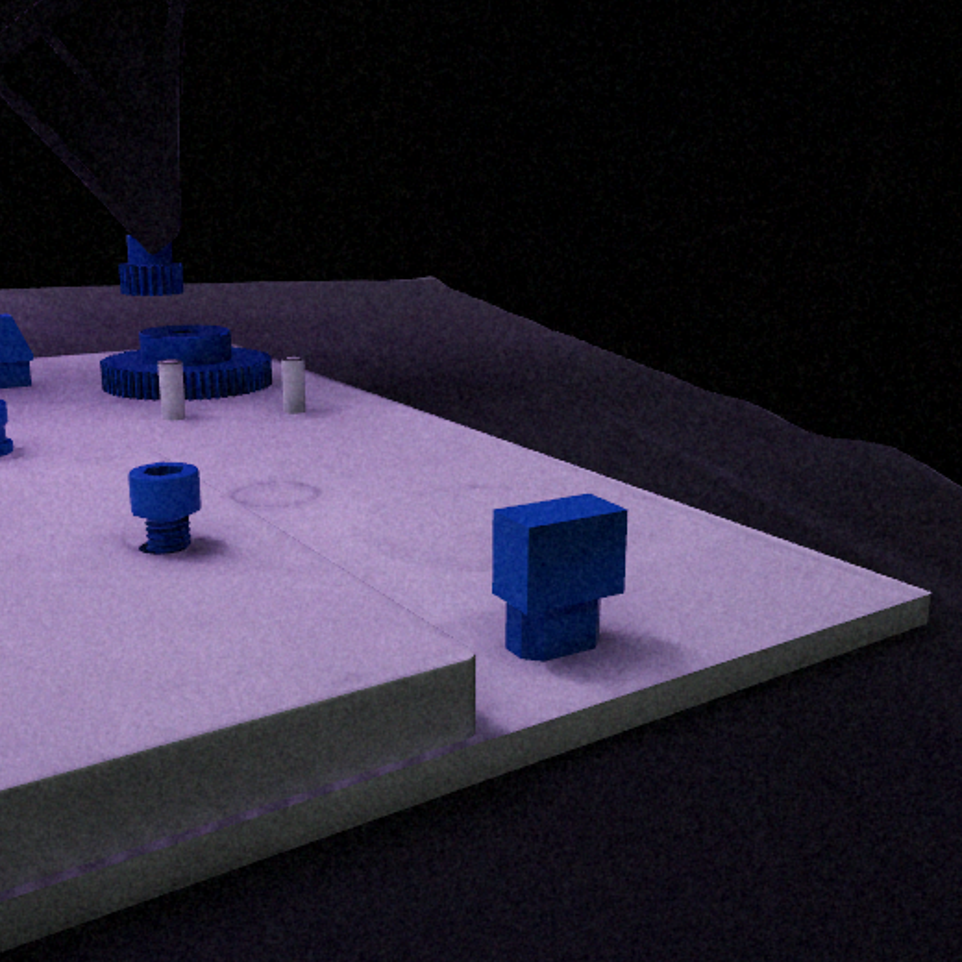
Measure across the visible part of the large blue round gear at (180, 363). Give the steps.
Physical span ≈ 6.2 cm
Endpoints: (99, 363), (271, 363)
Span in the image = 271 - 99 = 172 px
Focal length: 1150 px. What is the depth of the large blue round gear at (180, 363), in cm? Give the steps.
Distance from the camera = focal length * physical span / span in the image = 1150 * 6.2 / 172 = 41.5 cm
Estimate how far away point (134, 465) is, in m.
0.28
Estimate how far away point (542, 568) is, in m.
0.20
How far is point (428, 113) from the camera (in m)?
1.15
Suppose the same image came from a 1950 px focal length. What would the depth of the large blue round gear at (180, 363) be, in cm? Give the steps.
Distance from the camera = focal length * physical span / span in the image = 1950 * 6.2 / 172 = 70.3 cm
